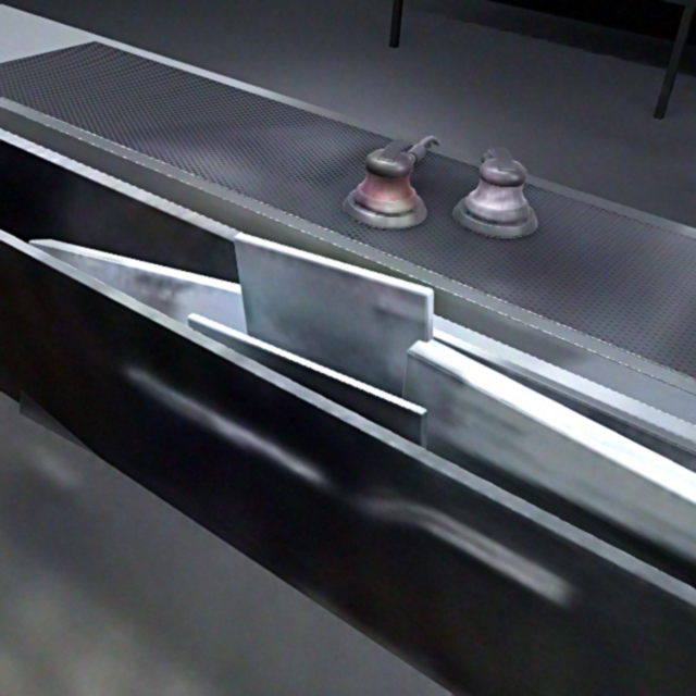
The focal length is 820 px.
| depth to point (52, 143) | 52.4 in |
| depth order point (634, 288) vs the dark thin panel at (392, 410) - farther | Point (634, 288) |
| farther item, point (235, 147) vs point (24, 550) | Point (235, 147) |
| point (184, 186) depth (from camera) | 48.4 in |
